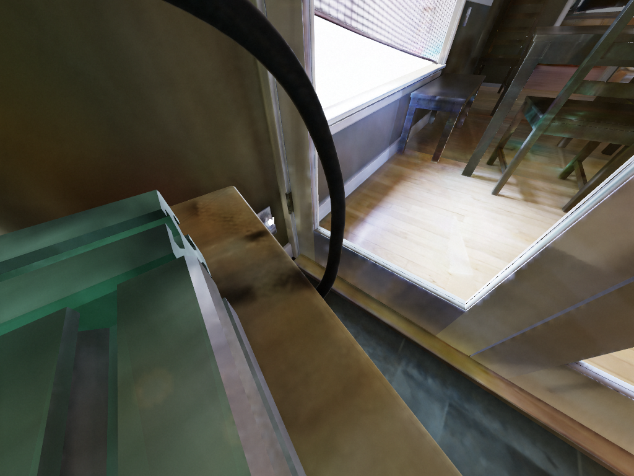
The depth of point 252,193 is 66.4 cm.
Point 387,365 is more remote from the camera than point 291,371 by 63.3 cm.
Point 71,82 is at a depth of 29.7 cm.
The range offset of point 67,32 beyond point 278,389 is 21.7 cm.
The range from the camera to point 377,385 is 6.1 cm.
